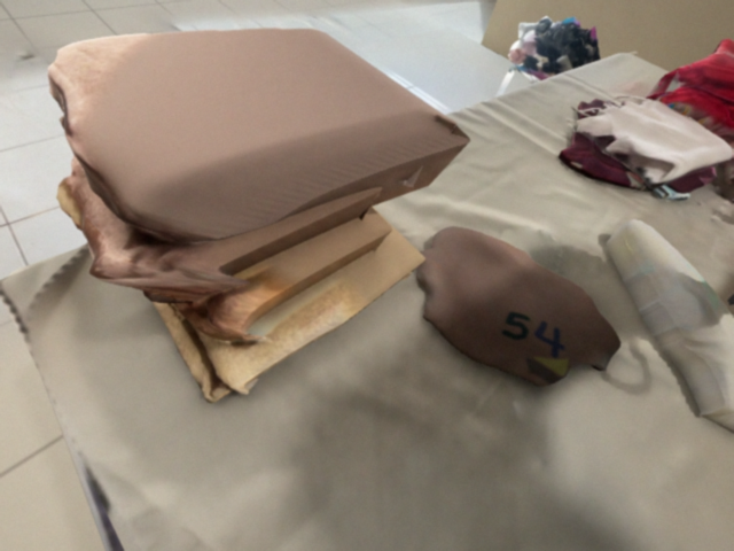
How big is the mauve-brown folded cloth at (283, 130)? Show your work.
Physical size ≈ 23.5 cm
Edges: (68, 144), (452, 120)
Apparent size = sqrt((452 - 68)^2 + (144 - 120)^2) = 385 px
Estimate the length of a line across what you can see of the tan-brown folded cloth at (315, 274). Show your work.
Physical size ≈ 19.1 cm
Edges: (200, 331), (383, 242)
Apparent size = sqrt((383 - 200)^2 + (331 - 242)^2) = 203 px
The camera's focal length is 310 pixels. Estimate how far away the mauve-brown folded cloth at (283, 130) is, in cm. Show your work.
Distance = focal length * physical size / apparent size = 310 * 23.5 / 385 = 18.9 cm
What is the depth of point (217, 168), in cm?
17.2
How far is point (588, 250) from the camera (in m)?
0.46
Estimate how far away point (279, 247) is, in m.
0.24
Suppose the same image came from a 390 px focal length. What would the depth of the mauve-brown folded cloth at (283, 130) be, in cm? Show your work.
Distance = focal length * physical size / apparent size = 390 * 23.5 / 385 = 23.8 cm
